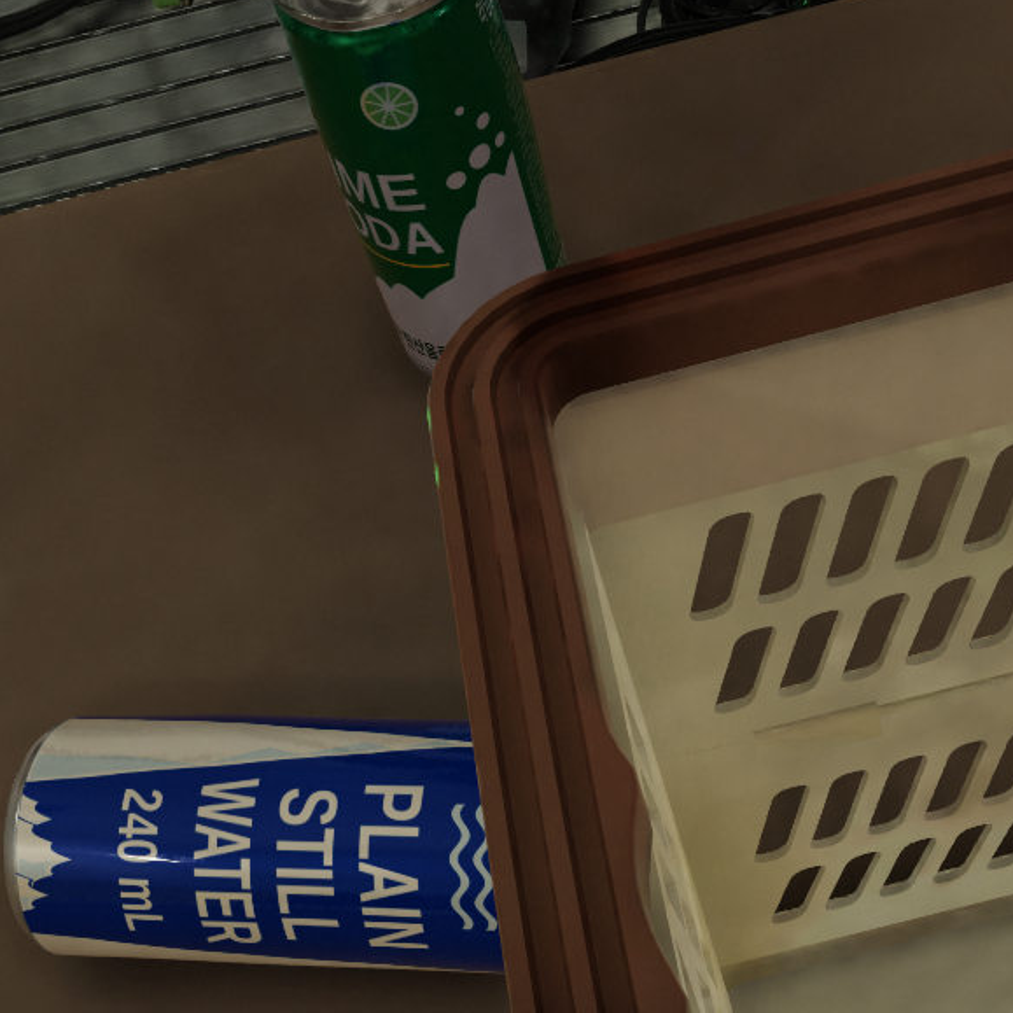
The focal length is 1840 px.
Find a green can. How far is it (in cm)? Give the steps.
Location: (471, 223)
Opposite edges: (331, 162), (526, 93)
Size in the image = sqrt((526 - 331)^2 + (162 - 93)^2) = 207 px
Actual size: about 5.2 cm
Depth = focal length * actual size / size in the image = 1840 * 5.2 / 207 = 46.2 cm
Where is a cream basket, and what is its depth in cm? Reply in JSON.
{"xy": [893, 305], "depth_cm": 24.1}
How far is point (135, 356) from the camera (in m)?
0.556
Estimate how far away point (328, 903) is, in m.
0.376
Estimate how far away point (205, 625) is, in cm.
48.2
